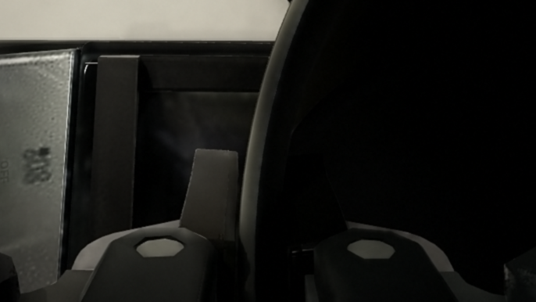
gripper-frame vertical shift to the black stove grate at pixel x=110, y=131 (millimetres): down by 22
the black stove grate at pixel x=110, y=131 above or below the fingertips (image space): above
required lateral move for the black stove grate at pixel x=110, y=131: left
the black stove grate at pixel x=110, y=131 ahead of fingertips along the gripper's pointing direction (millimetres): 127
